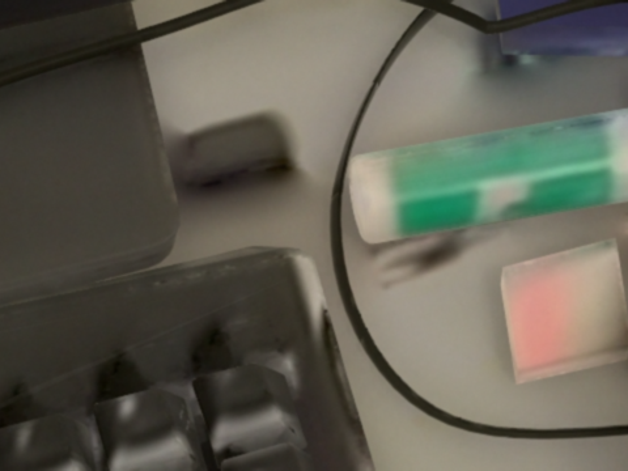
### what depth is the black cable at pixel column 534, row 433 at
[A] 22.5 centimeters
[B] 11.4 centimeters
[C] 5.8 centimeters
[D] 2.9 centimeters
[A]

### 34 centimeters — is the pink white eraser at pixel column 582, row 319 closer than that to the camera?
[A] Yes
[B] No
[A]

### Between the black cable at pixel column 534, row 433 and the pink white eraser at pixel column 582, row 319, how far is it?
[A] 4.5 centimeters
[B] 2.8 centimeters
[B]

